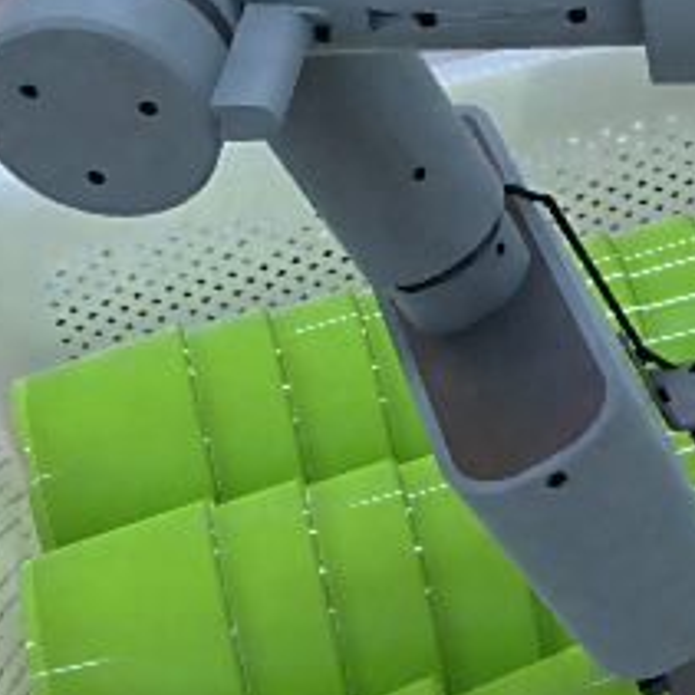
distance the point at (x=387, y=611) and the point at (x=281, y=518)
Report lengths in centimetres.
5.2 centimeters

I wonder if the point at (x=387, y=611) is further away from the camera than the point at (x=209, y=255). True or false?
false

How much distance separates the camera from the point at (x=271, y=462)? Report lengths in centimetres.
79.0 centimeters

How far off is the point at (x=410, y=367) from whoever took this picture? Report lengths in centimetres.
52.3 centimeters

Could you check if the point at (x=70, y=686) is closer to the camera than 97 centimeters? True or false?
true

Work out how far the point at (x=281, y=518) is from the camera's viewpoint. Report lengths in centimetres.
72.1 centimeters

